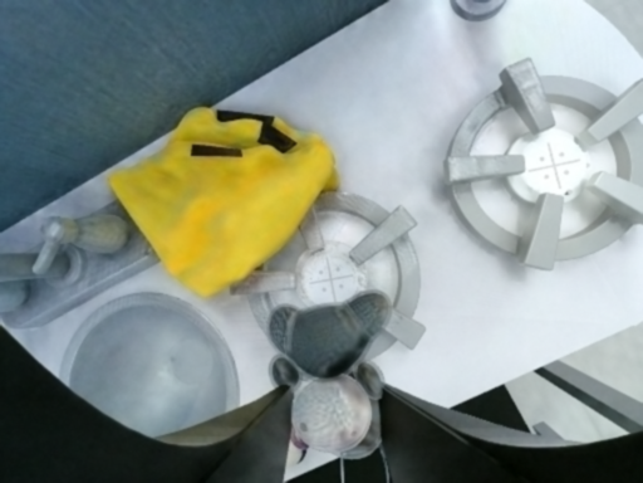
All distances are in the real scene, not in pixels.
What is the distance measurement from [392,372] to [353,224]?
0.115m

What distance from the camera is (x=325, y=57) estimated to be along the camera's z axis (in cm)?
20.4

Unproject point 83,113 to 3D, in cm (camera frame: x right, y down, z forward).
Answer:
(-16.0, -8.5, 16.8)

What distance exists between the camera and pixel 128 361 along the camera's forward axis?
0.251 meters

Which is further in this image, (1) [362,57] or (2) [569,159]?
(1) [362,57]

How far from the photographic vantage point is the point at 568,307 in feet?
0.580

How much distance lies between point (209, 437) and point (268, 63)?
0.779 feet

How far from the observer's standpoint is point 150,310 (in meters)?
0.234

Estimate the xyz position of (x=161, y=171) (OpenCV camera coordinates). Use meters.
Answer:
(-0.115, -0.050, 0.180)

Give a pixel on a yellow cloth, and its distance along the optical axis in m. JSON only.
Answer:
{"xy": [230, 171], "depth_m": 0.174}

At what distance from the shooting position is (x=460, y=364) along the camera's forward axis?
0.183 meters

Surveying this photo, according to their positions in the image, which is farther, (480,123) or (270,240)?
(480,123)

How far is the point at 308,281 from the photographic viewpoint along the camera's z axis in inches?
7.21

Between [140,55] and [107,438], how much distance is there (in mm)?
207

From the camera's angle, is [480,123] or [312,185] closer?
[312,185]

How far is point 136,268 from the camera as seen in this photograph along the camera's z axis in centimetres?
20.5

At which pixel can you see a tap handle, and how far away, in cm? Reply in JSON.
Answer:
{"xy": [116, 237], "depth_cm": 18.5}

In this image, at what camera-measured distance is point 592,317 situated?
0.175 metres

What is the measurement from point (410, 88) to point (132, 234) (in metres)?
0.246
